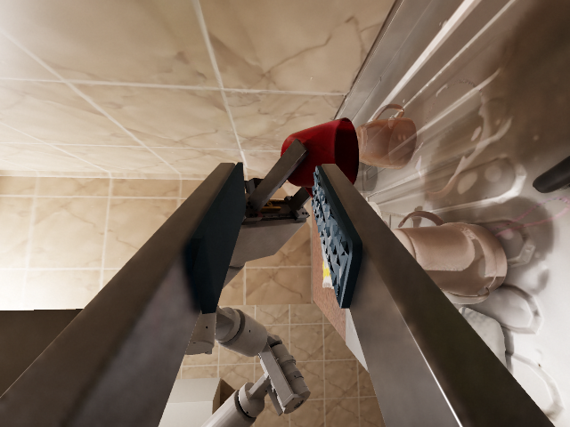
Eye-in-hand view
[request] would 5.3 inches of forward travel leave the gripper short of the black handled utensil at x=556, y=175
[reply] No.
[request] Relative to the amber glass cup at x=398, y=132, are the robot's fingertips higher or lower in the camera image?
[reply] The robot's fingertips are lower in the camera image.
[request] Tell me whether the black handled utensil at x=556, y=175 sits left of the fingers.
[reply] No.
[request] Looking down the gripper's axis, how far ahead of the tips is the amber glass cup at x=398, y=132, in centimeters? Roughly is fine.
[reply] 29 centimeters forward.
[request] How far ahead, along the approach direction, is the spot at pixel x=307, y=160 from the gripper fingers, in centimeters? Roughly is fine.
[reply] Around 15 centimeters forward.
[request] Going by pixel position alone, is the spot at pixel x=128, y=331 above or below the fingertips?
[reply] In the picture, the spot at pixel x=128, y=331 is below the fingertips.
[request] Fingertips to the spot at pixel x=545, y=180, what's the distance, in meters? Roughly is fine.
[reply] Something like 0.23 meters.
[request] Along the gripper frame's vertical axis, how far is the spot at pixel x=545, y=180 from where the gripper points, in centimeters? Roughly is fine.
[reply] The gripper should go 3 centimeters down.
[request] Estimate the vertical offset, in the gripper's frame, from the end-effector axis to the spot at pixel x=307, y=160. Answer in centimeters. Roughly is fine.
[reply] Go 3 centimeters down.
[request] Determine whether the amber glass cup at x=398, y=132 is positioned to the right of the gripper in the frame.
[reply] Yes.
